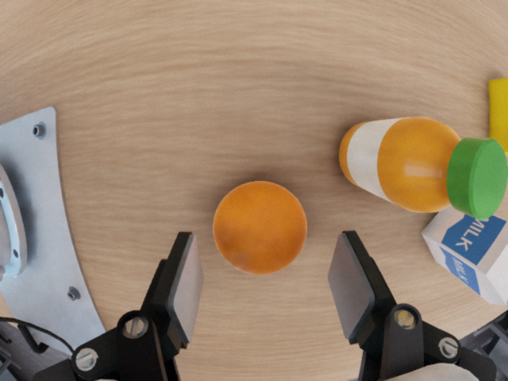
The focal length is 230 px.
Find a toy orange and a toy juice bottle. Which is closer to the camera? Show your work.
Toy orange: at (258, 244), depth ≈ 9.8 cm
Toy juice bottle: at (424, 148), depth ≈ 6.6 cm
Compare the depths: 6.6 < 9.8
Closer to the camera: toy juice bottle
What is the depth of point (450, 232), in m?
0.12
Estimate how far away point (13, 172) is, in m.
0.13
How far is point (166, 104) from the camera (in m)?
0.13
